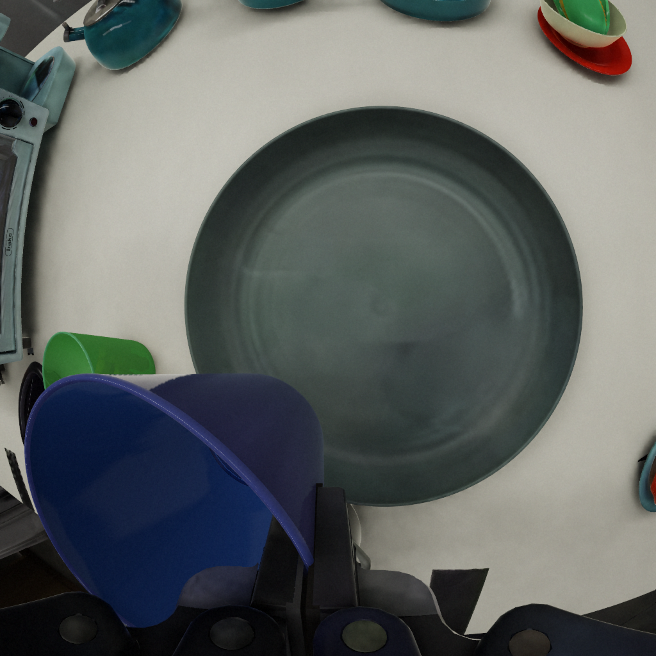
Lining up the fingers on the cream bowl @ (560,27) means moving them 18.9 centimeters to the right and 28.0 centimeters up.
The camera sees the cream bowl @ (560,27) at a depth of 14.3 centimeters.
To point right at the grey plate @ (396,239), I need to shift 4.7 centimeters to the right and 9.3 centimeters up.
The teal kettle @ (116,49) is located 44.0 centimeters from the end effector's fingertips.
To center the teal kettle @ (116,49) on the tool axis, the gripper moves 22.5 centimeters to the left and 33.7 centimeters up.
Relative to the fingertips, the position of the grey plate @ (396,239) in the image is higher.
